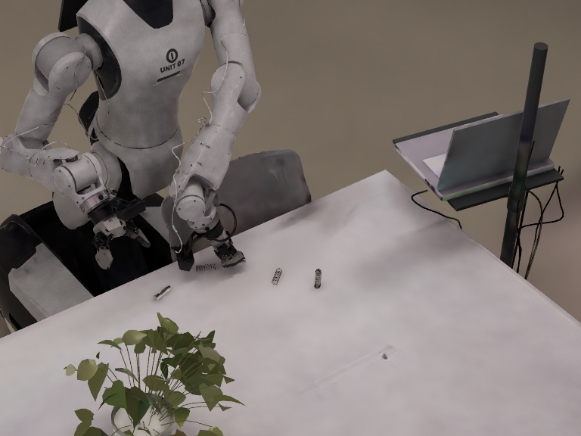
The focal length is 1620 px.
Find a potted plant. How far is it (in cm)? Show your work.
Position in the image: (142, 411)
Edge pixels: (111, 415), (222, 356)
Span in the image = sqrt((222 - 111)^2 + (415 - 356)^2) = 126 px
Actual span ≈ 29.1 cm
Distance = focal length * actual span / span in the image = 1620 * 29.1 / 126 = 374.1 cm
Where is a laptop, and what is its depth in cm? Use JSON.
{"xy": [458, 151], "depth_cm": 418.3}
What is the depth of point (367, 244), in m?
4.344
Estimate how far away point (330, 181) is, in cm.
575.8
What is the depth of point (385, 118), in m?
6.068
